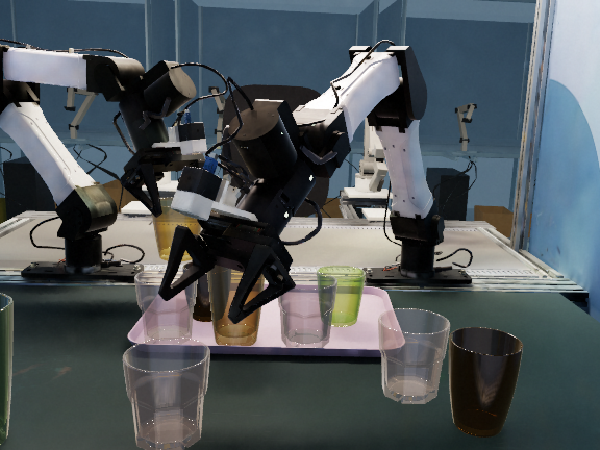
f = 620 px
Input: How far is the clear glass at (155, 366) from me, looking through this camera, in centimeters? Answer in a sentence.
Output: The distance from the camera to the clear glass at (155, 366) is 65.4 cm.
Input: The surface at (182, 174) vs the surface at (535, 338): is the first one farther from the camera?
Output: no
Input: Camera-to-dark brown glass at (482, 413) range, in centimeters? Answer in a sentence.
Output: In this image, the depth of the dark brown glass at (482, 413) is roughly 62.8 cm.
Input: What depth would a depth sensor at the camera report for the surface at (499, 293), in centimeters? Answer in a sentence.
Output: By my estimate, the surface at (499, 293) is 110.9 cm from the camera.
